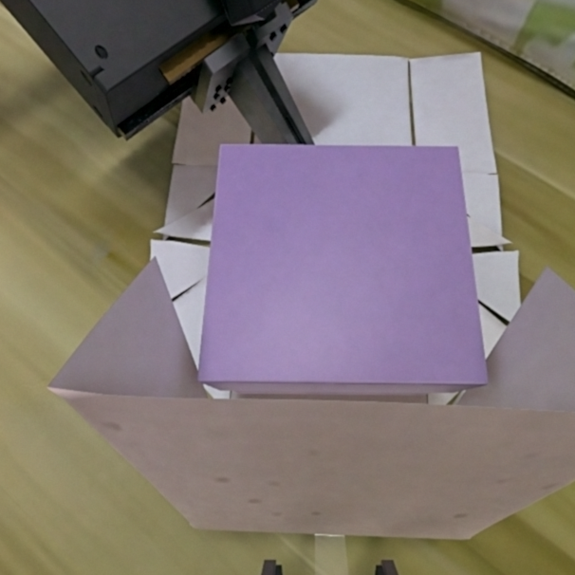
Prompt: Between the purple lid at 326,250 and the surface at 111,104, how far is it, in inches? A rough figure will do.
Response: 5

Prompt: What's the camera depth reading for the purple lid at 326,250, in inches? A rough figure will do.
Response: 5

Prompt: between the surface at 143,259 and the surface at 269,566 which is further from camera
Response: surface at 143,259

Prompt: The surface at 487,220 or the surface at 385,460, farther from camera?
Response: surface at 487,220

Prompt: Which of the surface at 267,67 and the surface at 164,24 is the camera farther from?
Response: surface at 267,67

